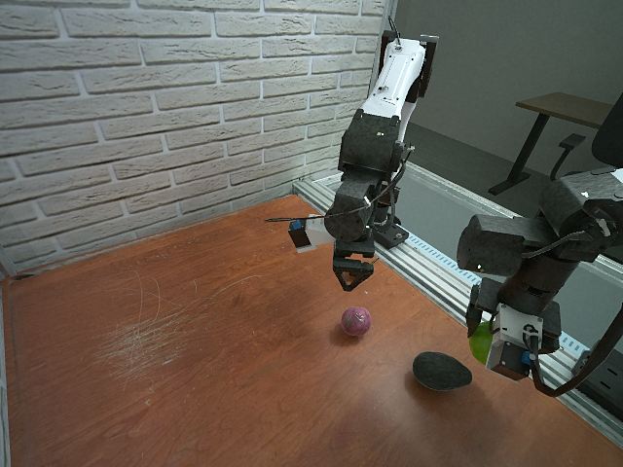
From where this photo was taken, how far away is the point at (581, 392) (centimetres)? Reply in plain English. The point at (581, 392) is at a depth of 56.6 centimetres.
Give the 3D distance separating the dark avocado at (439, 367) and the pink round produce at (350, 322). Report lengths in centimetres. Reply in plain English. The distance separating the dark avocado at (439, 367) and the pink round produce at (350, 322) is roughly 15.7 centimetres.
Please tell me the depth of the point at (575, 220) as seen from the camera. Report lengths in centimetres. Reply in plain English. The camera is separated from the point at (575, 220) by 33.3 centimetres.
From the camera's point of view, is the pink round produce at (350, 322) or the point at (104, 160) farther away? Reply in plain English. In this photo, of the point at (104, 160) and the pink round produce at (350, 322), the more distant one is the point at (104, 160).
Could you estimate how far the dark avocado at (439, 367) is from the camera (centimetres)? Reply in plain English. From the look of it, the dark avocado at (439, 367) is 51.2 centimetres from the camera.
